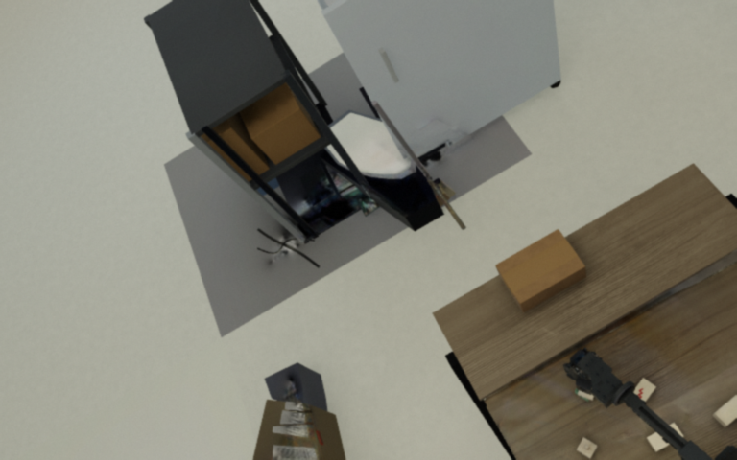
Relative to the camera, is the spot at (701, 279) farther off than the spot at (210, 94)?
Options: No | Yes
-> No
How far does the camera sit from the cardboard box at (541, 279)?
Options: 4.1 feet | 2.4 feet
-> 4.1 feet
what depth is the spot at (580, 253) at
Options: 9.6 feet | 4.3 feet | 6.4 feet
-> 4.3 feet
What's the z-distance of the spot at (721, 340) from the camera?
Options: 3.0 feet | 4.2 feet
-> 4.2 feet
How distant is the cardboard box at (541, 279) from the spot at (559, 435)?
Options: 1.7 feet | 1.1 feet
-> 1.1 feet
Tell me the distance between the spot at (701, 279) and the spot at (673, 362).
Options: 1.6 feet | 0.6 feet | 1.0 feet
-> 0.6 feet
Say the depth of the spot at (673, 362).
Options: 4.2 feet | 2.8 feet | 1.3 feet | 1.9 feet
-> 4.2 feet
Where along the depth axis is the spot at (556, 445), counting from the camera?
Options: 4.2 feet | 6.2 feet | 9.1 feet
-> 4.2 feet
